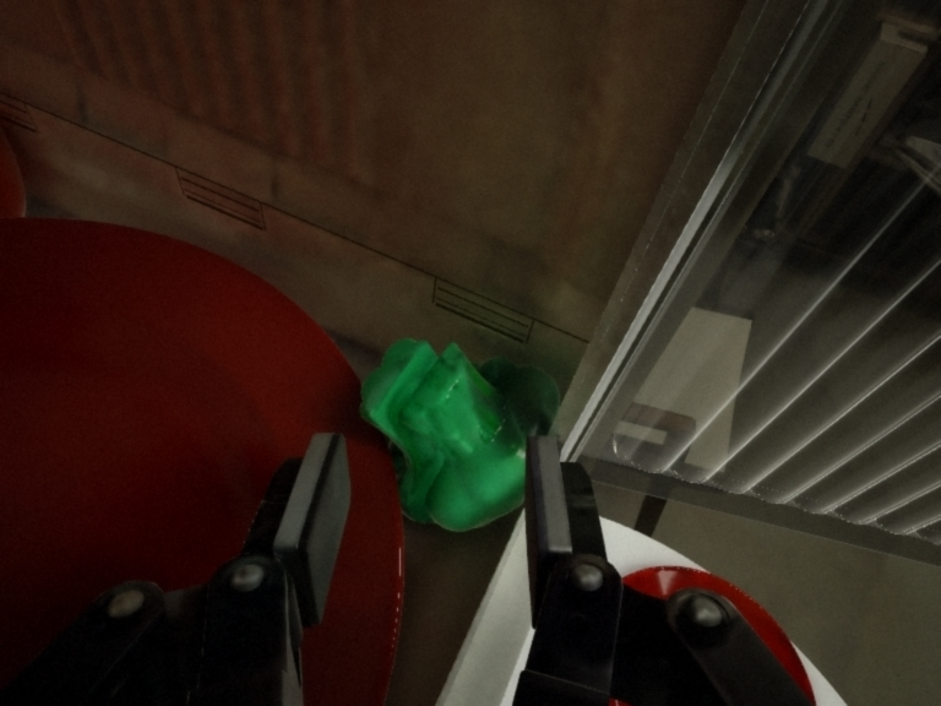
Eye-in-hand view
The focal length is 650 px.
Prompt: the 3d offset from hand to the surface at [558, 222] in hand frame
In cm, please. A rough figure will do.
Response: 3 right / 4 up / 5 forward

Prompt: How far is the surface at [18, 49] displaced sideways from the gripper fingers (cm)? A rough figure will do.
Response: 15 left

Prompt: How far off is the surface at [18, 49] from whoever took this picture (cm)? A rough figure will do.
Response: 22

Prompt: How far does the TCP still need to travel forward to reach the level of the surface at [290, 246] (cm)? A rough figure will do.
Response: 10

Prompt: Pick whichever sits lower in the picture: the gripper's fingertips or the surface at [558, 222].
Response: the gripper's fingertips

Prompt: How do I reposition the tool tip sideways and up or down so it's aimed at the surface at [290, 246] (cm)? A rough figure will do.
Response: 5 left / 2 up

